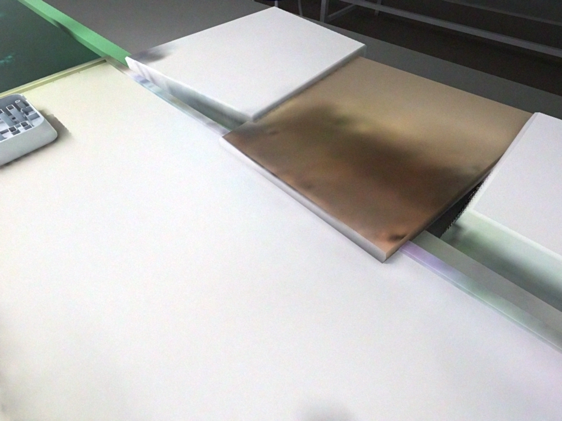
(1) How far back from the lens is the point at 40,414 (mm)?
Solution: 170
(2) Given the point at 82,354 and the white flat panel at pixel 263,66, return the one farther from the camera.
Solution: white flat panel at pixel 263,66
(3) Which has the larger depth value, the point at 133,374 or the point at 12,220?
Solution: point at 12,220
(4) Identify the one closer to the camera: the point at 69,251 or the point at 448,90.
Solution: point at 69,251
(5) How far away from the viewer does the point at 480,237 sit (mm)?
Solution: 229
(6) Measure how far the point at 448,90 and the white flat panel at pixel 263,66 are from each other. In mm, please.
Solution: 265
